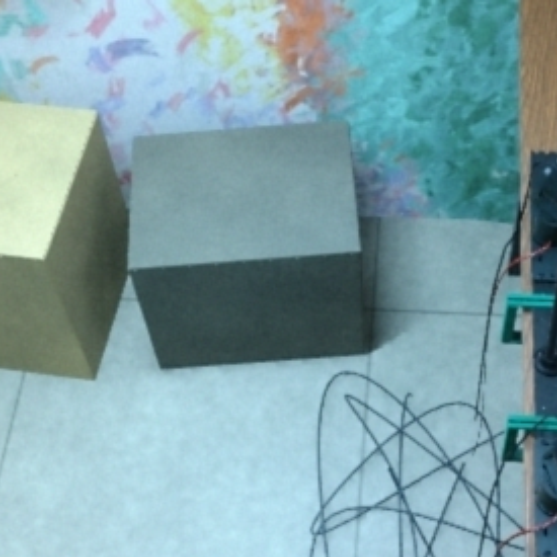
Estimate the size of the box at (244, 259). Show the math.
Real span ≈ 55.6 cm
Opposite edges: (234, 127), (252, 362)
Span in the image = √((252 − 234)² + (362 − 127)²) = 236 px
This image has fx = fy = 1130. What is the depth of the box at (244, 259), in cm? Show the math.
Depth = focal length × real span / span in the image = 1130 × 55.6 / 236 = 266.2 cm
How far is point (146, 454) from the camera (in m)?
2.649
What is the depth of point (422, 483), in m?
2.570
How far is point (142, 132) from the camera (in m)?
2.780
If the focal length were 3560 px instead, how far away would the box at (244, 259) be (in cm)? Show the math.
Depth = focal length × real span / span in the image = 3560 × 55.6 / 236 = 838.7 cm
